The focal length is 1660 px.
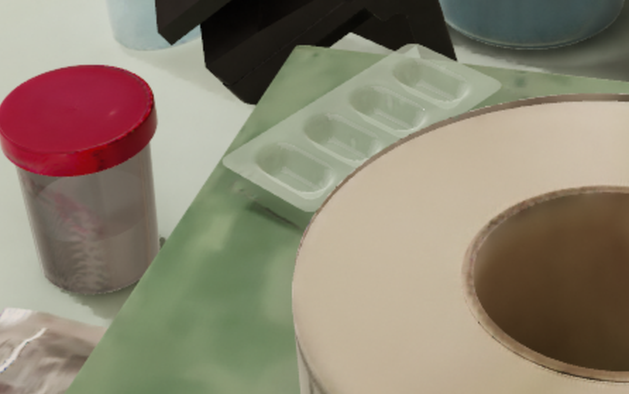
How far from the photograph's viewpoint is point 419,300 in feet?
0.861

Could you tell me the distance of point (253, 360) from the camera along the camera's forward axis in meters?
0.318

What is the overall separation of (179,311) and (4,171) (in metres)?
0.265

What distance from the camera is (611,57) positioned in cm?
61.6

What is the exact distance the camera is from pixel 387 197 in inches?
11.18

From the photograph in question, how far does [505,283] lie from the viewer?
0.934 feet

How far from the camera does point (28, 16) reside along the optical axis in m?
0.664

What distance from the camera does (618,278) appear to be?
0.957 ft

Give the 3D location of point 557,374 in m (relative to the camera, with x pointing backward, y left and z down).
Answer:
(-0.247, -0.036, 0.026)

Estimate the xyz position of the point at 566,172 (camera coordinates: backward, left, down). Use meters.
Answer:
(-0.286, -0.043, -0.004)

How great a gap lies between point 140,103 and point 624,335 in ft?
0.778

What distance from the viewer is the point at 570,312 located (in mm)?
297

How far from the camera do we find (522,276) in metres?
0.287

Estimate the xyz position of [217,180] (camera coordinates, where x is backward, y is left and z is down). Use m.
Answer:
(-0.364, 0.021, -0.004)
